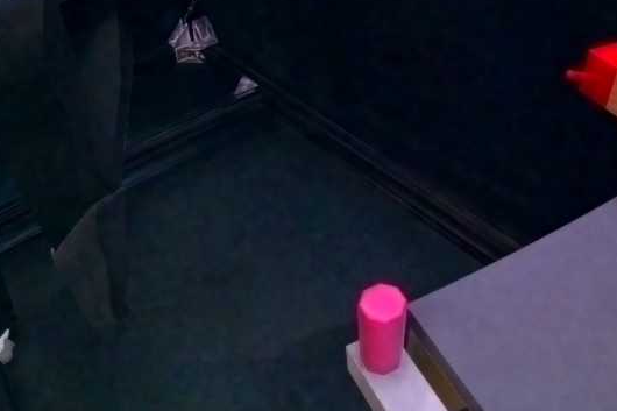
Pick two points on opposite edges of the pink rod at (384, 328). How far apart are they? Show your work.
True size: about 1.2 cm
Opposite edges: (358, 326), (404, 331)
Size in pixels = sqrt((404 - 358)^2 + (331 - 326)^2) = 46 px
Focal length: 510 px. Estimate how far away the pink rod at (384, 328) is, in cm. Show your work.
Depth = focal length * true size / size in pixels = 510 * 1.2 / 46 = 13.3 cm
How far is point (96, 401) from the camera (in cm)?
25.5
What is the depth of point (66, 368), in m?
0.270
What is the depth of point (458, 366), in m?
0.133
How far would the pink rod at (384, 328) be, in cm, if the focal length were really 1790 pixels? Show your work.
Depth = focal length * true size / size in pixels = 1790 * 1.2 / 46 = 46.7 cm
